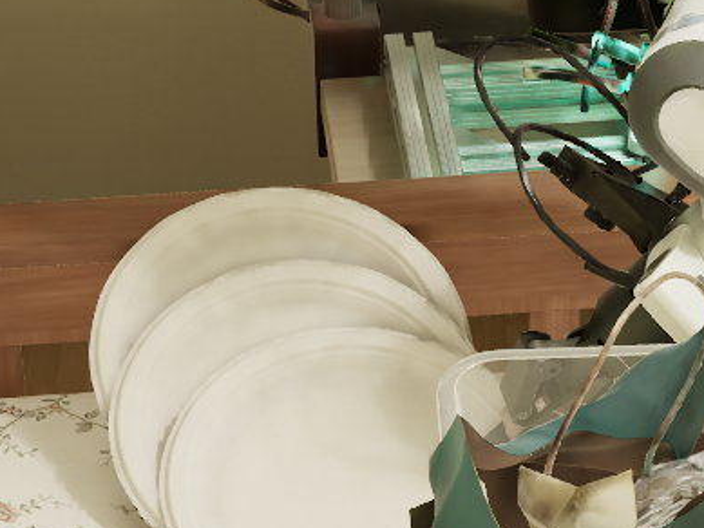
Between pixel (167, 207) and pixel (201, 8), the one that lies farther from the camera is pixel (201, 8).
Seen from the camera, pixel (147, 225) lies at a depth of 8 ft.
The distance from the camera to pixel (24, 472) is 8 ft.
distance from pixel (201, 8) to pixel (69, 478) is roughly 6 ft
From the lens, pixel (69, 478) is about 8 ft away.
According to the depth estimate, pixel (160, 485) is 7 ft from the camera.
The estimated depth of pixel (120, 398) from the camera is 8 ft.
